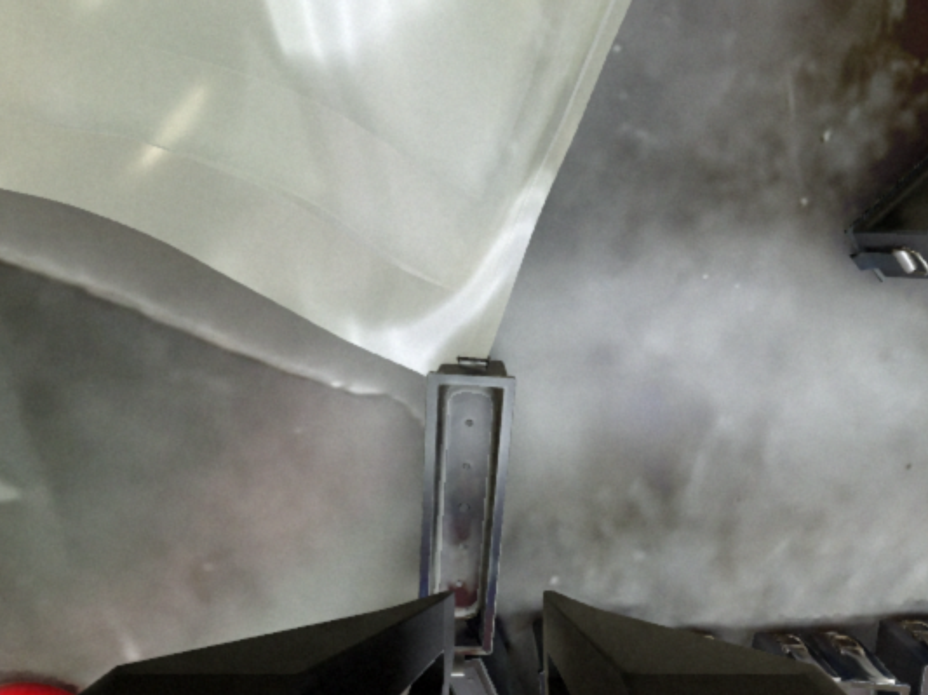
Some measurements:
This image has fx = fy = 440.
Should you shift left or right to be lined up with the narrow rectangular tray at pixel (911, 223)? Right
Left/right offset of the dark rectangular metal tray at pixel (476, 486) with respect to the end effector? Left: 1.3 cm
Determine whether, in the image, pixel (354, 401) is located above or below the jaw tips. Above
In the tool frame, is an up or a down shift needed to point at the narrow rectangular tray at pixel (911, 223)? Up
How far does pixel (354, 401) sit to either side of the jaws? Left: 7.1 cm
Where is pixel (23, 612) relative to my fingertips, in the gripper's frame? Left: 24.6 cm, then down: 6.3 cm, then forward: 12.1 cm
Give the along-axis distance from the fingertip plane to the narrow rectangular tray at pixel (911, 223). 5.6 cm
